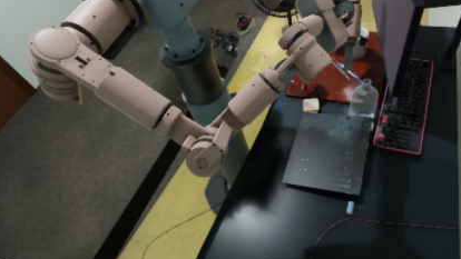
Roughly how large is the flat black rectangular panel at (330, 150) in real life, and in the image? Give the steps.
Physical size ≈ 24.1 cm
Opposite edges: (293, 144), (366, 156)
Size in the image = √((366 − 293)² + (156 − 144)²) = 74 px
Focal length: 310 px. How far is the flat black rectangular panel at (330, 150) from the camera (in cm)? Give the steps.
Distance = focal length × physical size / size in the image = 310 × 24.1 / 74 = 101.0 cm
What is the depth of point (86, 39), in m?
0.642
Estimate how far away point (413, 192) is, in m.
0.926
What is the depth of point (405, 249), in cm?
84.1
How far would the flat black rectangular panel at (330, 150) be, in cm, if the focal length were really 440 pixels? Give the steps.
Distance = focal length × physical size / size in the image = 440 × 24.1 / 74 = 143.3 cm
